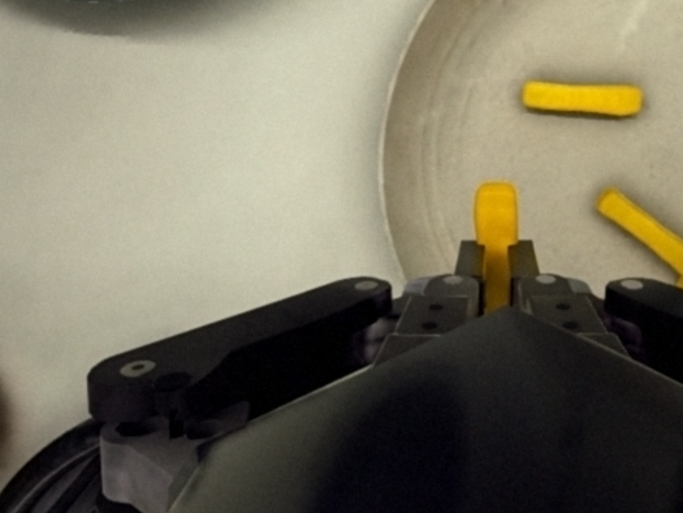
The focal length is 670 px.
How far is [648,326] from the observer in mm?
127

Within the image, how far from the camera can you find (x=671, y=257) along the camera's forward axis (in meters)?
0.278

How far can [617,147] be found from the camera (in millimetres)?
280

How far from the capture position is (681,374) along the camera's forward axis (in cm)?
12.1

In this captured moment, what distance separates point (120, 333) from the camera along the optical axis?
370 millimetres

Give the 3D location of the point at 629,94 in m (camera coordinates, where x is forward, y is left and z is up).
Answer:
(0.262, -0.124, 0.069)

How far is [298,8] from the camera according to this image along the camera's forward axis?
0.302 meters

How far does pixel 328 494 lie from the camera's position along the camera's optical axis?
0.148 feet

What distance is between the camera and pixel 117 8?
32.1 cm

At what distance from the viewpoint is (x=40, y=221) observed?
36.1 centimetres
